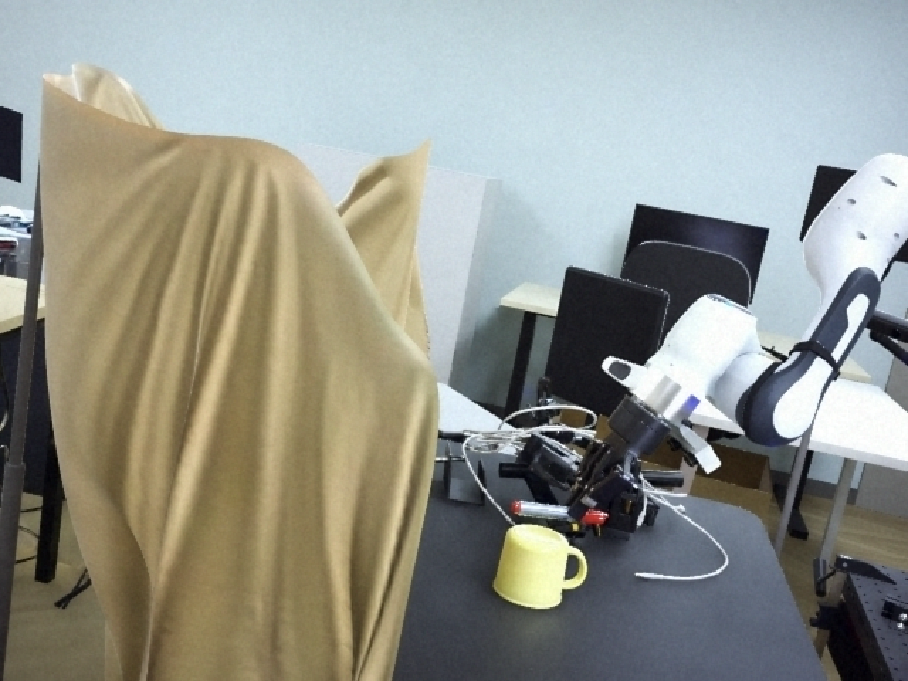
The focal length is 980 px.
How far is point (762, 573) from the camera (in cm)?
157.9
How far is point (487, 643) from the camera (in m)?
1.187
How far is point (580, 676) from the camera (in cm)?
115.1
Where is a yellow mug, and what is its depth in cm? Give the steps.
Position in the image: (519, 569)
Endpoints: (532, 608), (552, 530)
Span in the image = sqrt((552 - 532)**2 + (608 - 530)**2) = 81 px
Physical span ~ 11.1 cm
Depth = focal length * physical span / span in the image = 980 * 11.1 / 81 = 134.3 cm
